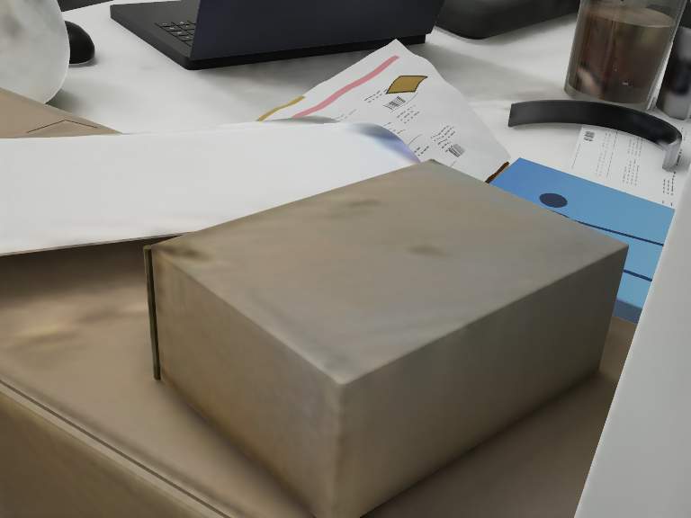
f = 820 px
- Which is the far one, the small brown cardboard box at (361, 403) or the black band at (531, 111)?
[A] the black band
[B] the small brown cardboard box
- [A] the black band
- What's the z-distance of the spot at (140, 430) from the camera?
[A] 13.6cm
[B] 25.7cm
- [B] 25.7cm
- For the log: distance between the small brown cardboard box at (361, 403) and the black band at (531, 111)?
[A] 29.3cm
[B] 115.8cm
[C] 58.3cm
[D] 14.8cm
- [C] 58.3cm
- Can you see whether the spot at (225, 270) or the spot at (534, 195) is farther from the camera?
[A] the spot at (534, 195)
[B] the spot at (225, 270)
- [A] the spot at (534, 195)
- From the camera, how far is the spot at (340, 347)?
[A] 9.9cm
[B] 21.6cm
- [B] 21.6cm
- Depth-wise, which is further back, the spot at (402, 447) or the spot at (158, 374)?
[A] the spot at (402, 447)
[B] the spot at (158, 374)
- [B] the spot at (158, 374)
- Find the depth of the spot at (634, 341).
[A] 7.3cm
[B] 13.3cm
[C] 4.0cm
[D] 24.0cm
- [B] 13.3cm
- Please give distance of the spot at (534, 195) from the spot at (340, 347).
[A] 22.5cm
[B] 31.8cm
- [B] 31.8cm
